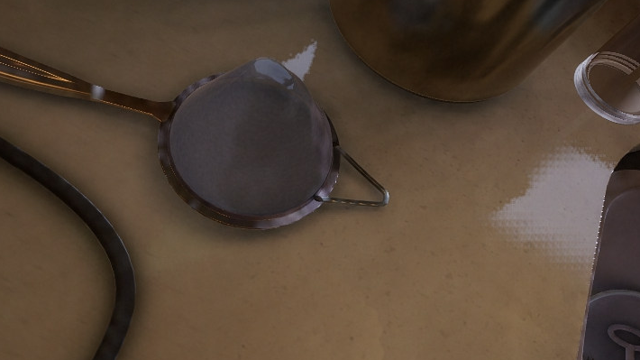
Is the cone strainer at (250, 122) more remote from the camera than point (318, 286)? Return a boolean. -> False
Range to the power cord at (36, 171)? In millimeters, please. -> 214 mm
is point (558, 67) further away than 200 mm from cam
Return a boolean. -> True
Distance of point (96, 279) from camera < 400 mm? Return a boolean. -> True
Please compute the straight-line distance between the cone strainer at (250, 122) and point (96, 279). In millimeters, please. -> 103 mm
What depth does the camera see point (414, 103) at? In millimeters, please. -> 287 mm
Compare point (311, 24) with point (205, 233): which one is closer to the camera? -> Point (205, 233)
Checking: how far is point (7, 189) from my camera right now? In millimeters, please. -> 217 mm
